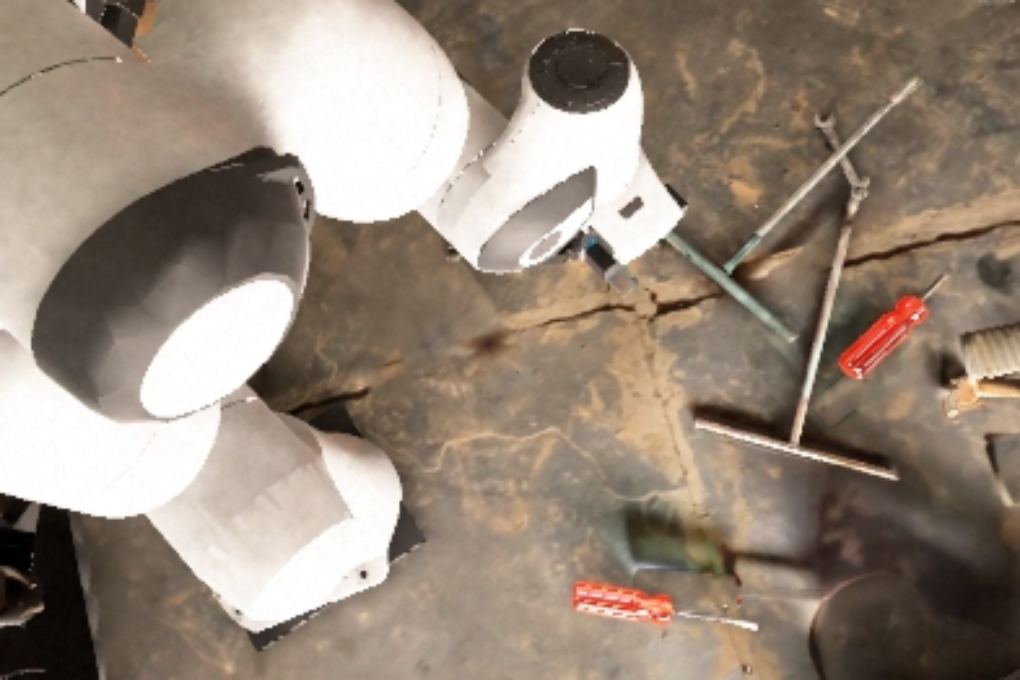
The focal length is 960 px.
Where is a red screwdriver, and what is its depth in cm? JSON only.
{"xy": [896, 320], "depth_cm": 91.7}
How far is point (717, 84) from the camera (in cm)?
104.1
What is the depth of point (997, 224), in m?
0.950
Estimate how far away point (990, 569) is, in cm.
87.2
